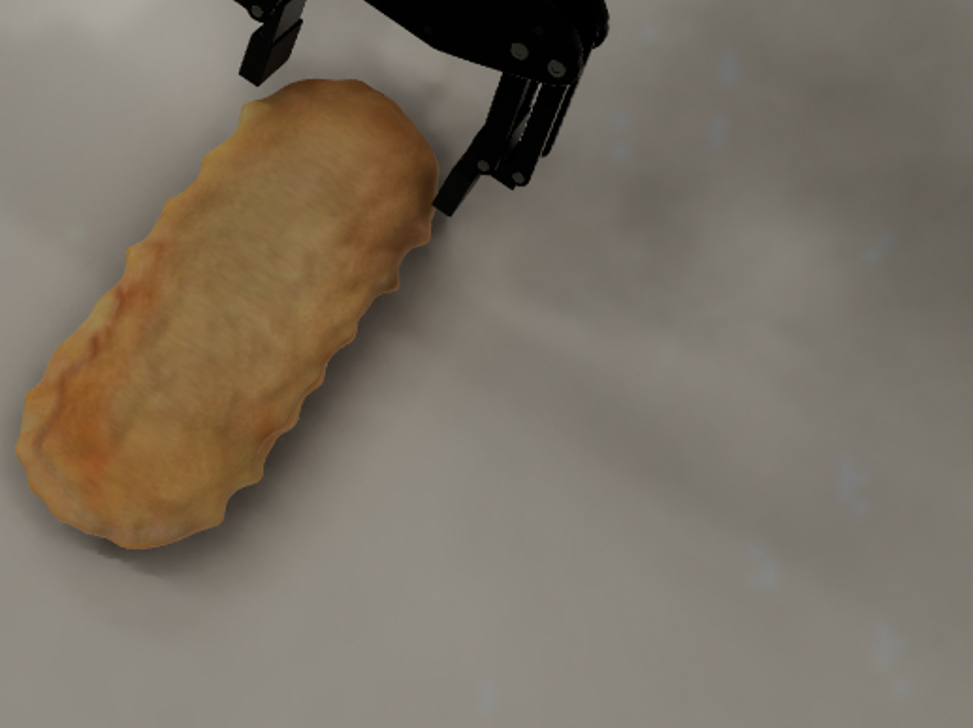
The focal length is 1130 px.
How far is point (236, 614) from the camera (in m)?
0.343
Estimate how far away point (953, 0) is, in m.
0.407
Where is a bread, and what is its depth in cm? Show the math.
Location: (313, 256)
Edges: (76, 528), (386, 96)
Size in the image = √((386 − 76)² + (528 − 96)²) = 532 px
Real size ≈ 15.0 cm
Distance from the camera = focal length × real size ÷ size in the image = 1130 × 15.0 ÷ 532 = 31.9 cm
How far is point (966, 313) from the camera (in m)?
0.393
